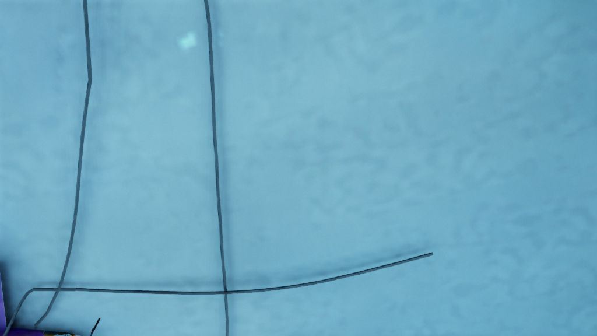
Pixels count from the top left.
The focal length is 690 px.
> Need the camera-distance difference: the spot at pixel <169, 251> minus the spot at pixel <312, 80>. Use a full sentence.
The range offset of the spot at pixel <169, 251> beyond the spot at pixel <312, 80> is 2.2 cm.
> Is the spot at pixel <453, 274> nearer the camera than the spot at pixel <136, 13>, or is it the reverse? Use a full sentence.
Of the spot at pixel <453, 274> and the spot at pixel <136, 13>, nearest the camera position is the spot at pixel <136, 13>.
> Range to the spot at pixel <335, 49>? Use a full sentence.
The image puts the spot at pixel <335, 49> at a depth of 14.1 cm.
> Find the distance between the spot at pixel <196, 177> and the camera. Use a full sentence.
From the viewpoint of this photo, the spot at pixel <196, 177> is 15.6 cm away.
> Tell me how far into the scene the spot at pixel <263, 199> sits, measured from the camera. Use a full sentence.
The camera depth at the spot at pixel <263, 199> is 15.9 cm.
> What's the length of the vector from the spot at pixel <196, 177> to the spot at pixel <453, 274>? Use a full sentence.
The actual distance between the spot at pixel <196, 177> and the spot at pixel <453, 274> is close to 6.7 cm.
